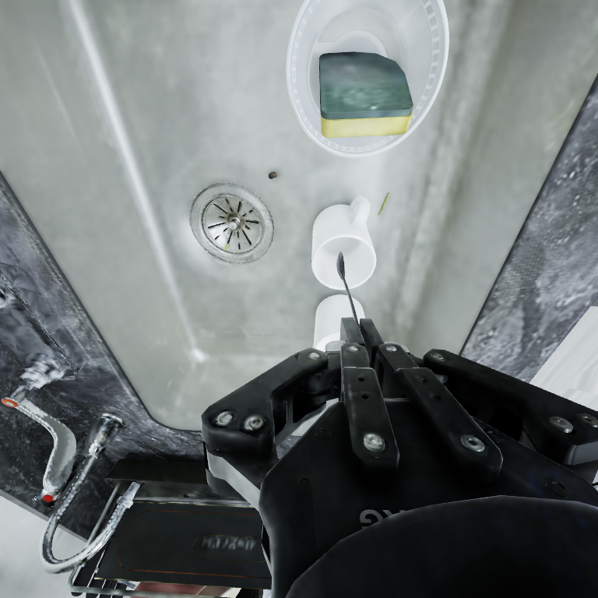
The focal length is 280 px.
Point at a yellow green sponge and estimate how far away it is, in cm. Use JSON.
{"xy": [380, 83], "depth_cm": 22.9}
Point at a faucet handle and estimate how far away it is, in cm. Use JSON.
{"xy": [59, 463], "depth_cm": 30.3}
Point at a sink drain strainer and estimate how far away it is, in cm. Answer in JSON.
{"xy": [239, 235], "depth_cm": 40.5}
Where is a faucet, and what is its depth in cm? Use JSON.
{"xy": [103, 435], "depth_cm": 38.6}
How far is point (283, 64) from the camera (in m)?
0.268
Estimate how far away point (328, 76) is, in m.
0.238
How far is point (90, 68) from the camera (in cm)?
27.0
